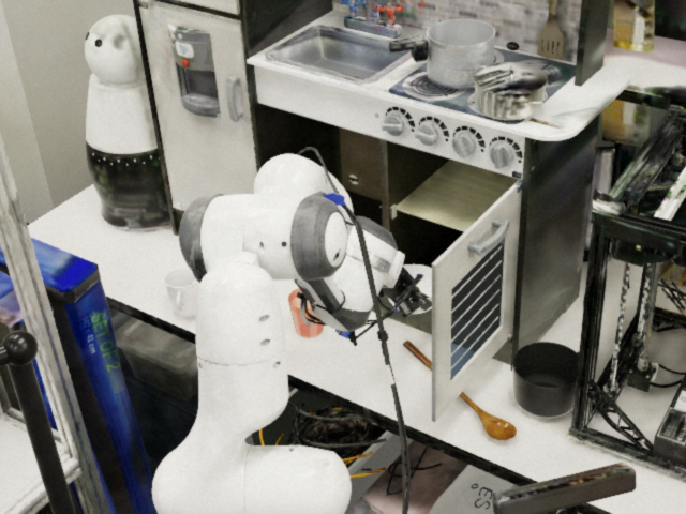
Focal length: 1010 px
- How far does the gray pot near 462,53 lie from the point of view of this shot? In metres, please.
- approximately 1.72m
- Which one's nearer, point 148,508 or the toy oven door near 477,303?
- the toy oven door near 477,303
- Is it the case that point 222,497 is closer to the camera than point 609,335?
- yep
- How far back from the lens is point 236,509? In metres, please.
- approximately 1.25m
